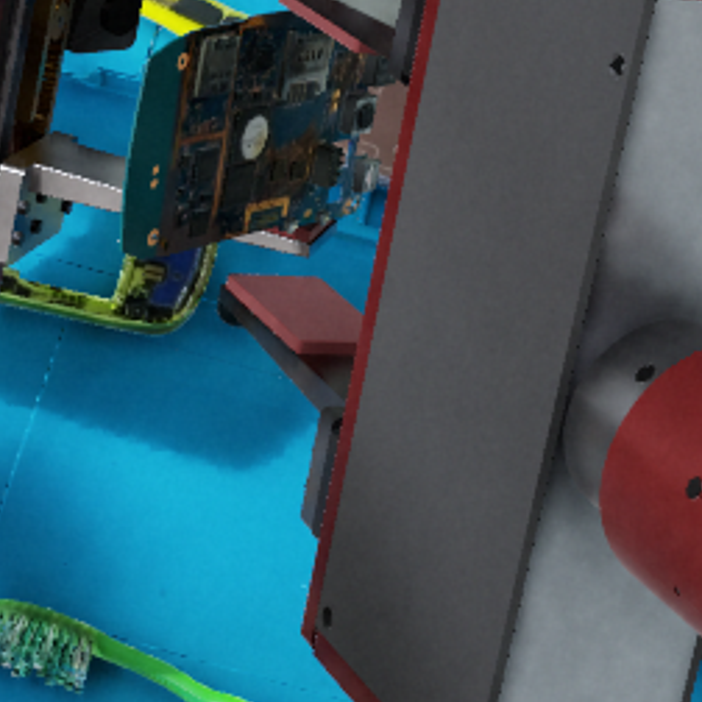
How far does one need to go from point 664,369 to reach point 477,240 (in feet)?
0.17

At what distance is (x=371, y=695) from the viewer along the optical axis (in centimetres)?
51.4

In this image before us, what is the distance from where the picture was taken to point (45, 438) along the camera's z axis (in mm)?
771

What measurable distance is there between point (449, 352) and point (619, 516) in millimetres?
65

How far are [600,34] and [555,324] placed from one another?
50 mm

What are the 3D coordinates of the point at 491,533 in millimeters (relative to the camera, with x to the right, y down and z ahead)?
(25, 32, 474)

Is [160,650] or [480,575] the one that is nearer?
[480,575]

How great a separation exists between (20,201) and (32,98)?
28 millimetres

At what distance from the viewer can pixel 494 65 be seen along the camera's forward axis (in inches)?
18.75

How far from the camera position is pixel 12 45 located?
63.1cm

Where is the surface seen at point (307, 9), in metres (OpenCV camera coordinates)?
(-0.009, -0.073, 0.567)

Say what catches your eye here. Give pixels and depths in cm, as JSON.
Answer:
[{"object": "green toothbrush", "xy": [40, 625], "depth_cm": 72.3}, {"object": "phone circuit board", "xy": [299, 93], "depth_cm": 60.8}]

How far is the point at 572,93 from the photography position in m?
0.45

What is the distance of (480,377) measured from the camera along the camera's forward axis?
1.570 feet

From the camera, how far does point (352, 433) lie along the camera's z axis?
0.52 meters

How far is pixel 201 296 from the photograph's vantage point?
2.653 feet
